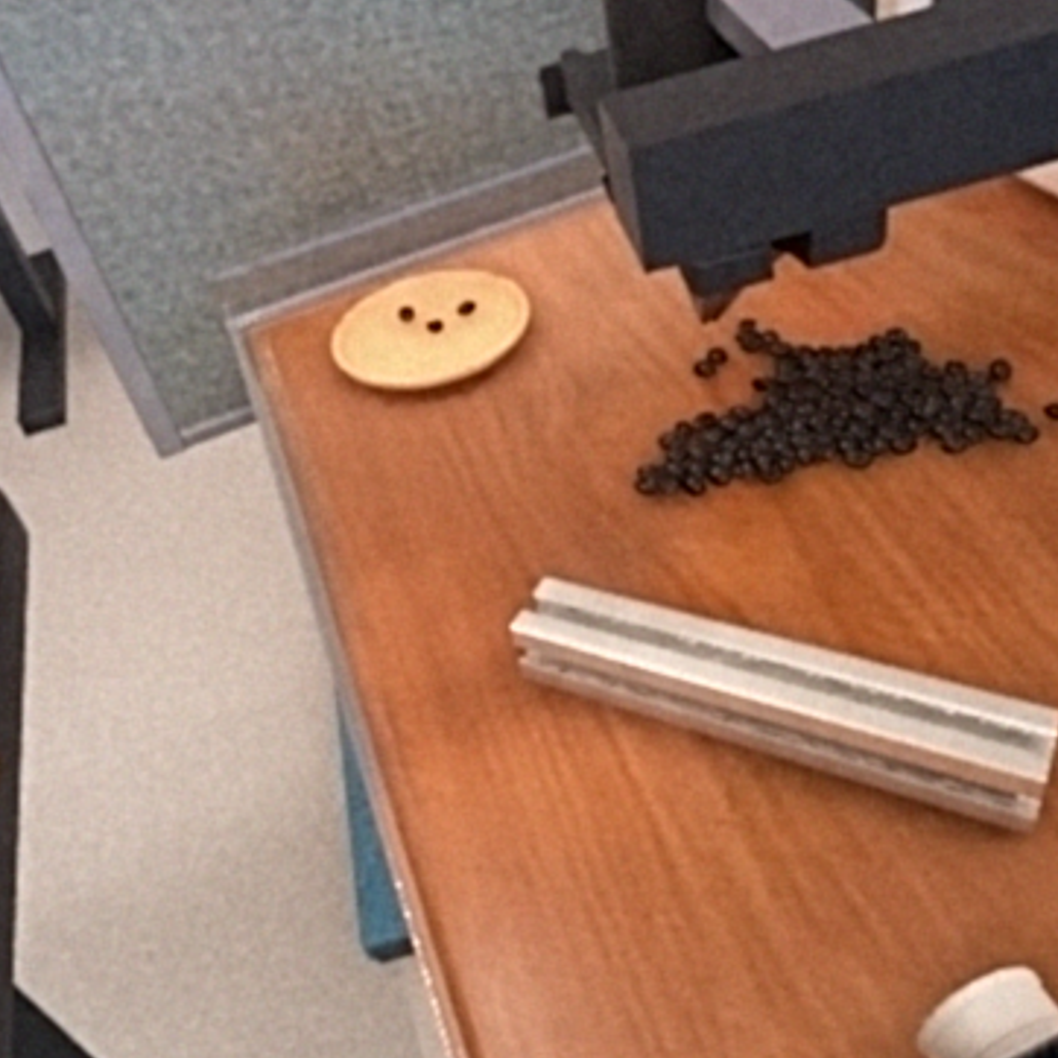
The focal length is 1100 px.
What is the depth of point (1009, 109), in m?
0.200
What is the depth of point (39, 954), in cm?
111.4
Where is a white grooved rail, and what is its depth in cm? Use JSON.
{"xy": [641, 670], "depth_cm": 28.1}
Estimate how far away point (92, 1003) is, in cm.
106.4
